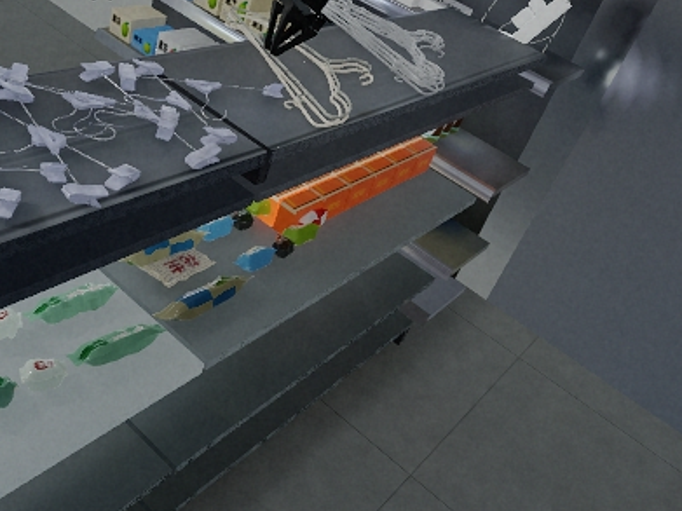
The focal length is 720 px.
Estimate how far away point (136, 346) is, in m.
1.305
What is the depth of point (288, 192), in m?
1.768
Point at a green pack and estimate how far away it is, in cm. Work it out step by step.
Pixel: (95, 354)
Edges: (71, 361), (163, 327)
Size in pixels = √((163 - 71)² + (361 - 327)²) = 98 px
Actual size ≈ 18.3 cm
Depth = focal length × actual size / size in pixels = 720 × 18.3 / 98 = 134.4 cm
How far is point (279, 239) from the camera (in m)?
1.669
